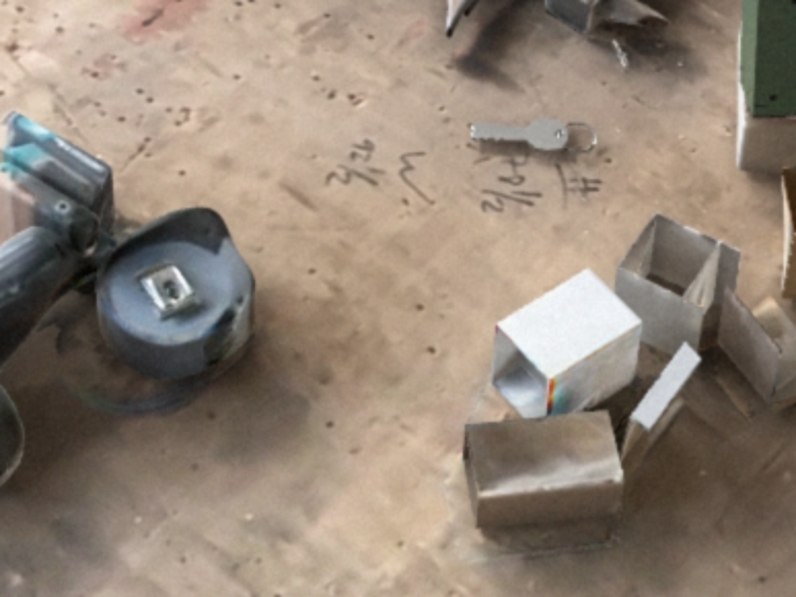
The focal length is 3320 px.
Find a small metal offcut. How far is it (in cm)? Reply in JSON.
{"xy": [665, 388], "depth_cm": 169.1}
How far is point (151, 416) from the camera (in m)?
1.722
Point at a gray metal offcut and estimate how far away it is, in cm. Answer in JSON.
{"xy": [757, 338], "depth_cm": 172.1}
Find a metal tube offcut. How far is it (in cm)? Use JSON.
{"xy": [507, 468], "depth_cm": 166.9}
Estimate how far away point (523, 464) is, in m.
1.672
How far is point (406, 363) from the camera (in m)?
1.751
